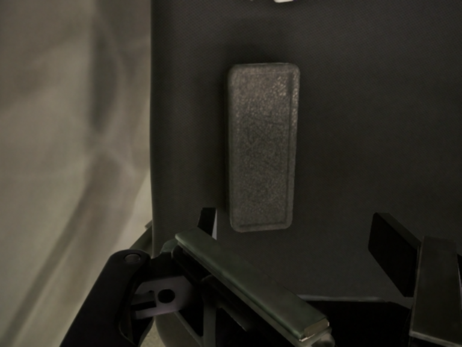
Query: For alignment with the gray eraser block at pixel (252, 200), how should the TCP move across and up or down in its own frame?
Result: To center the gray eraser block at pixel (252, 200) on the tool axis, the gripper moves 1.3 centimeters left and 2.3 centimeters down.
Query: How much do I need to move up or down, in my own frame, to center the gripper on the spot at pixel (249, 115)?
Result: 4.2 centimeters up.
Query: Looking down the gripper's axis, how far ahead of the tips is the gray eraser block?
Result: 8.0 centimeters more.
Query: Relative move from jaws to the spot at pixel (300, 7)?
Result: Estimate: 2.1 centimeters right, 11.7 centimeters up and 11.2 centimeters forward.
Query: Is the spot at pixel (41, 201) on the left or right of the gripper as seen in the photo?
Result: Confirmed: left.
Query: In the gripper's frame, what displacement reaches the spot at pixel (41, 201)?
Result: In the end effector's own frame, reaching the spot at pixel (41, 201) takes a move of 19.1 centimeters left, 3.3 centimeters down and 10.3 centimeters forward.
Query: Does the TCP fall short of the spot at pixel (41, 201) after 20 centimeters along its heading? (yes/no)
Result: no
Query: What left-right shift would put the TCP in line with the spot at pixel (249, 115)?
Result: For the spot at pixel (249, 115): 1.7 centimeters left.
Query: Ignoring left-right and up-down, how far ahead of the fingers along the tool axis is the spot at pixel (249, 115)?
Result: 7.9 centimeters along the approach axis.
